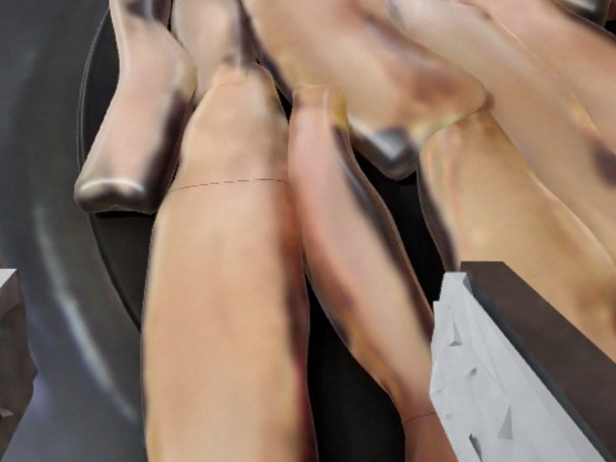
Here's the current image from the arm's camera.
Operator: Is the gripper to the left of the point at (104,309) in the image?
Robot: No
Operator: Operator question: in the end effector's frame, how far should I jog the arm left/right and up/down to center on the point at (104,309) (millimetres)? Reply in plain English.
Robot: The alignment correction needed for the point at (104,309) in the gripper's frame is 33 millimetres to the left and 41 millimetres down.
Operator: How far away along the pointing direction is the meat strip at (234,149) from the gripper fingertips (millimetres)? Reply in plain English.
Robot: Ignoring sideways offset, the meat strip at (234,149) is ahead of the fingertips along the gripper's axis by 106 millimetres.
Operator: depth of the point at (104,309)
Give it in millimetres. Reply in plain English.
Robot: The camera depth at the point at (104,309) is 166 millimetres.
